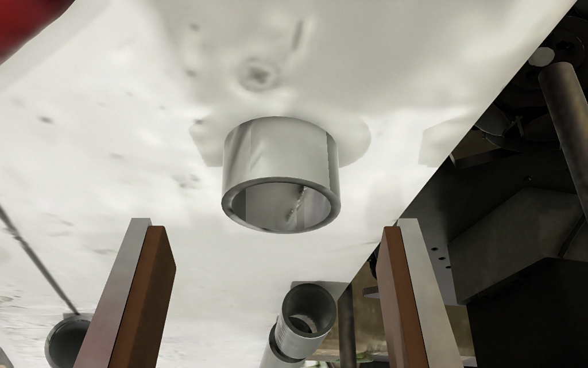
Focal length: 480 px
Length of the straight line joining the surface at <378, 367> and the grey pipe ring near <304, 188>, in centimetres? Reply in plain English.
The actual distance between the surface at <378, 367> and the grey pipe ring near <304, 188> is close to 87.0 cm.
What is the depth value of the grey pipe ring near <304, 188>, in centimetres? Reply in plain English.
Relative to the camera, the grey pipe ring near <304, 188> sits at a depth of 11.8 cm.
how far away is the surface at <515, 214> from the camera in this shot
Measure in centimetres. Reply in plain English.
Relative to the camera, the surface at <515, 214> sits at a depth of 43.0 cm.
